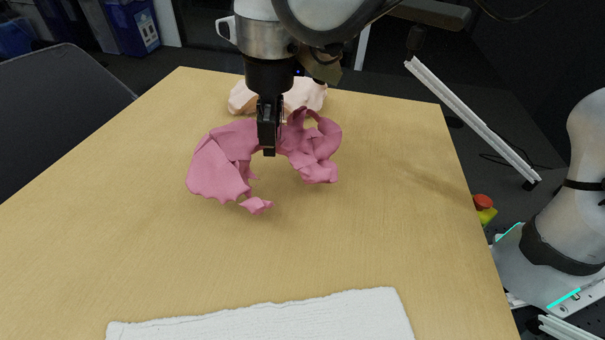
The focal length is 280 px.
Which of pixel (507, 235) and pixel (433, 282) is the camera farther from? It's pixel (507, 235).
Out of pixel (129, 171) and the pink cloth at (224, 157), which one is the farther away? Pixel (129, 171).
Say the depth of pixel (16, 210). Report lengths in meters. Maybe 0.509 metres.
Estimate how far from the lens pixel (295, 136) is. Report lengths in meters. It's roughly 0.503 metres from the lens.
